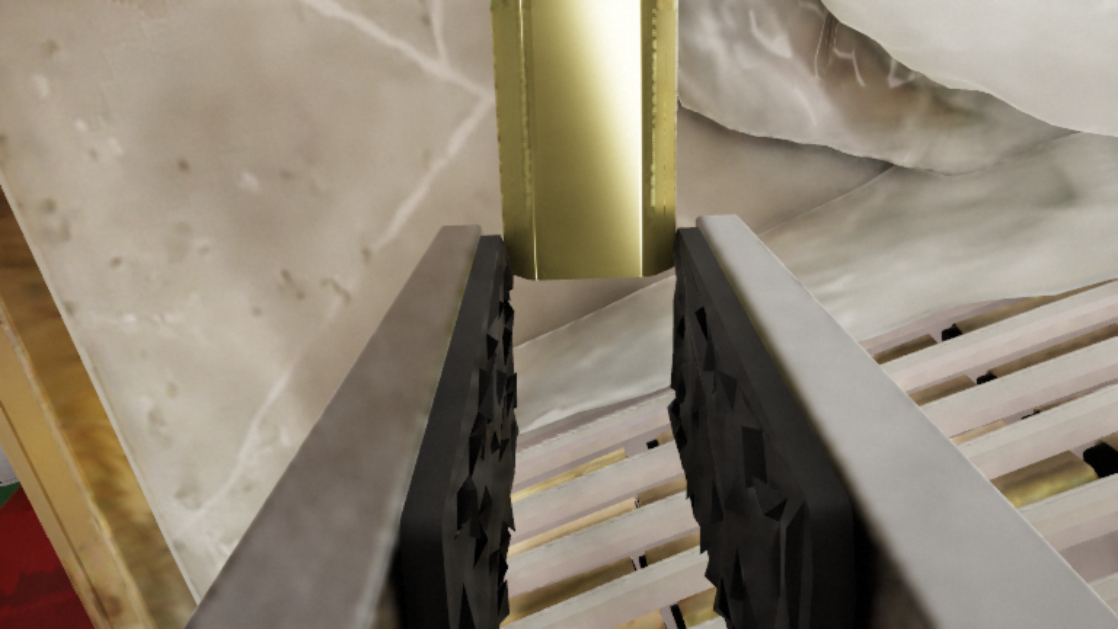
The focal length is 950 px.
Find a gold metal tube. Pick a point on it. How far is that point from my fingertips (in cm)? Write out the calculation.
Where the fingertips would meet: pixel (591, 336), depth ≈ 9.5 cm
Gold metal tube: pixel (616, 112), depth ≈ 8.3 cm
Forward = object depth − fingertip depth = 8.3 − 9.5 = -1.2 cm
Right of the fingertips ≈ 0.2 cm
Down from the fingertips ≈ -2.0 cm
Distance = √(forward² + right² + down²) = √((-1.2)² + 0.2² + (-2.0)²) = 2.3 cm
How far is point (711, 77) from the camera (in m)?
0.241
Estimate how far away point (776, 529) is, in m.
0.049
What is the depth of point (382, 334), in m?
0.065
